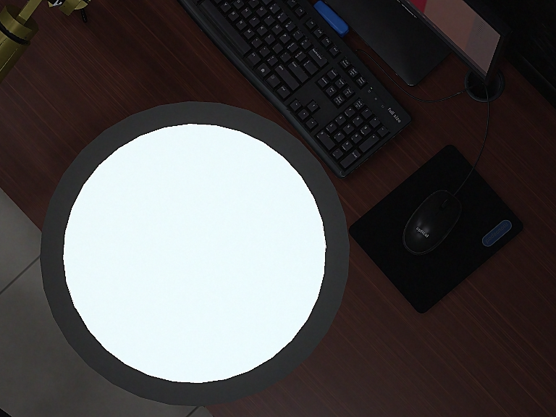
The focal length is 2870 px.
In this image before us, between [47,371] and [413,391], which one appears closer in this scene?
[413,391]

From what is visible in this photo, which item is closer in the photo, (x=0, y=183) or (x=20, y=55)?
(x=20, y=55)

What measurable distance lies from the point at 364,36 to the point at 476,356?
21.05 inches

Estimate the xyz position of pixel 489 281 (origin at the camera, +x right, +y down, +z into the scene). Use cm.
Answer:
(32.8, 11.4, 445.1)

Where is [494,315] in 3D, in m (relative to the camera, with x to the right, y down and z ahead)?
(0.334, 0.165, 4.441)

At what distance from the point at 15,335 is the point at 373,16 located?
1069 millimetres

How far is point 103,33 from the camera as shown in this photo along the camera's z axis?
4.54 meters

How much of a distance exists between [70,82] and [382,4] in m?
0.51

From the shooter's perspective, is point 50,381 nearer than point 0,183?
No

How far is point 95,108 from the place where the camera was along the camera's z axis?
4512mm

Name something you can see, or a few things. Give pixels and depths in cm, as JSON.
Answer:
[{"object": "small blue block", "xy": [344, 27], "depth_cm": 450.4}]

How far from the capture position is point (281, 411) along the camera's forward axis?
173.89 inches

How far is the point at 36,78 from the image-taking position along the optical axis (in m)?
4.52

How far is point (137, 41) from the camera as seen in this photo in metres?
4.53

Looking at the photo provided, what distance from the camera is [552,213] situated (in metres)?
4.47

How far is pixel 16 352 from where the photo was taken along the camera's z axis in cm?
519.7

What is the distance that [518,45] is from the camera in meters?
4.64

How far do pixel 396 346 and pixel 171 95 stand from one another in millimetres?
531
